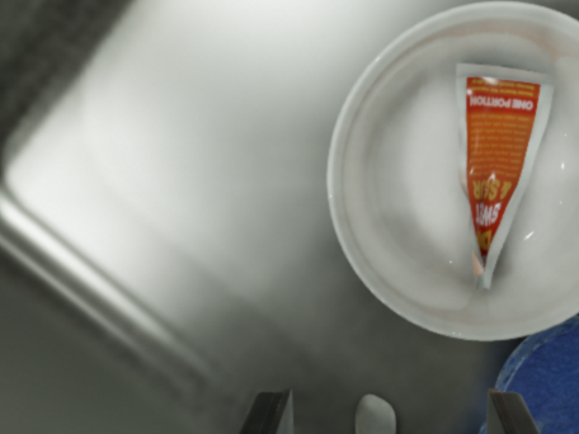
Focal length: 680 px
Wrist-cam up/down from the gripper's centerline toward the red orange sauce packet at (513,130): up
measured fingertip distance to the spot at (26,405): 157 millimetres
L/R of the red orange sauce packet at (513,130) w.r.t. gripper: right
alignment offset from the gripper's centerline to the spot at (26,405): left by 127 millimetres; down by 31 millimetres
